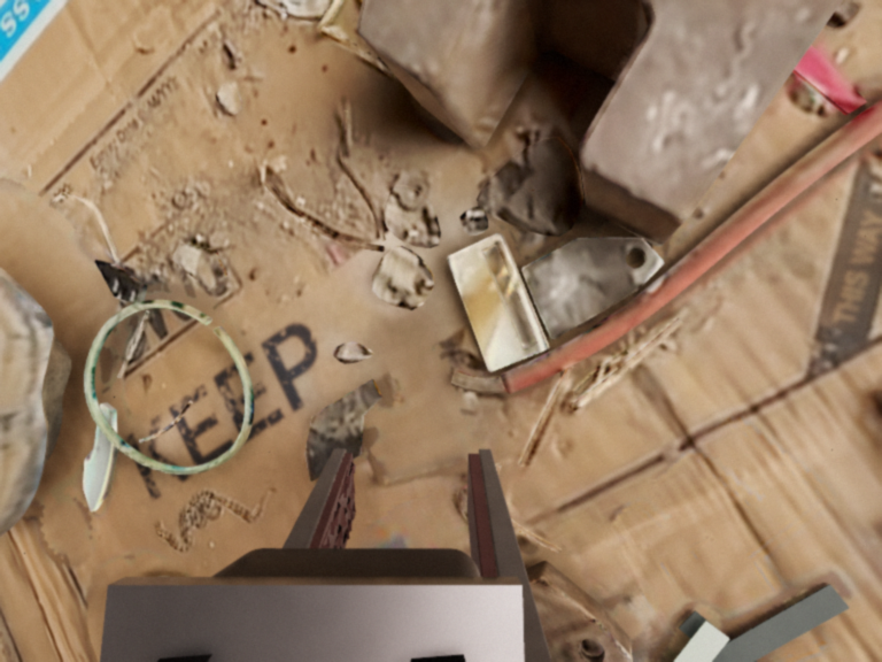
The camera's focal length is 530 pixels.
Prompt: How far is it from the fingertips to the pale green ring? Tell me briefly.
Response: Roughly 15.8 centimetres.

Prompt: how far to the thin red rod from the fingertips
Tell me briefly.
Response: 12.2 centimetres.

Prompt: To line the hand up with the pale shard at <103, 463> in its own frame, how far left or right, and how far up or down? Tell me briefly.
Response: It's 14.6 centimetres left and 3.8 centimetres down.

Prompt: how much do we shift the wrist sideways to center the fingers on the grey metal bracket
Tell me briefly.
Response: Something like 5.8 centimetres right.

